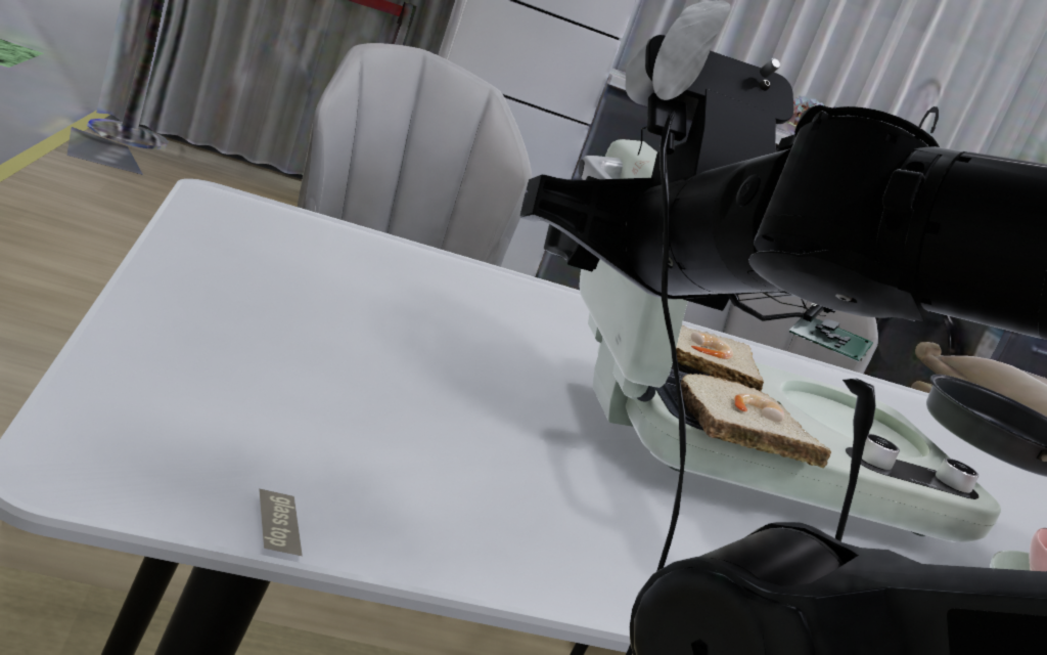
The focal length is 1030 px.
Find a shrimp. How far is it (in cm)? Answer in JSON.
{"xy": [774, 408], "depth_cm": 87.6}
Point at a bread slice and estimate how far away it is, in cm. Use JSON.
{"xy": [715, 404], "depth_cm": 86.8}
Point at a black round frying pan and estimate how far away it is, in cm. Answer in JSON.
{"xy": [1026, 449], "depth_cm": 95.6}
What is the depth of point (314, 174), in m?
1.948
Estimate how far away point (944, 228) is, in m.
0.340
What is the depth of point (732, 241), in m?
0.414
